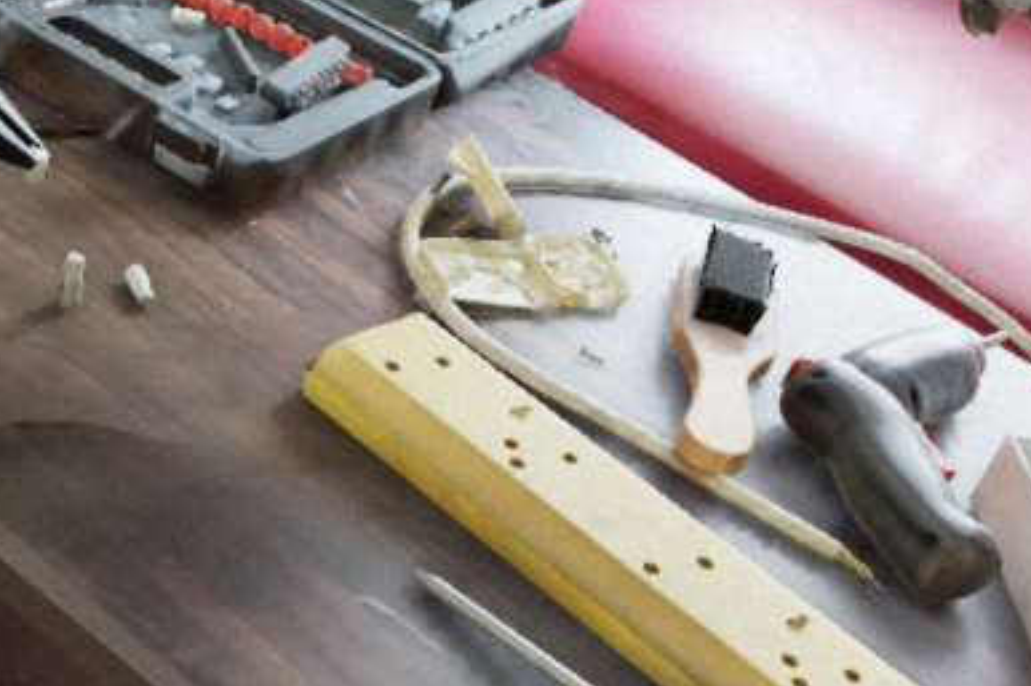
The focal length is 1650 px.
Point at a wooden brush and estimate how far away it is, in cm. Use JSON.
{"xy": [711, 286], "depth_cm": 75.1}
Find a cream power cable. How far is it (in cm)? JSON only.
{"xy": [778, 513], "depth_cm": 67.2}
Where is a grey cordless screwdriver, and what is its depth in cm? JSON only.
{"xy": [840, 407], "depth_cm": 70.1}
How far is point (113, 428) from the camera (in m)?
0.61
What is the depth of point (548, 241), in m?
0.80
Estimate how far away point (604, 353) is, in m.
0.75
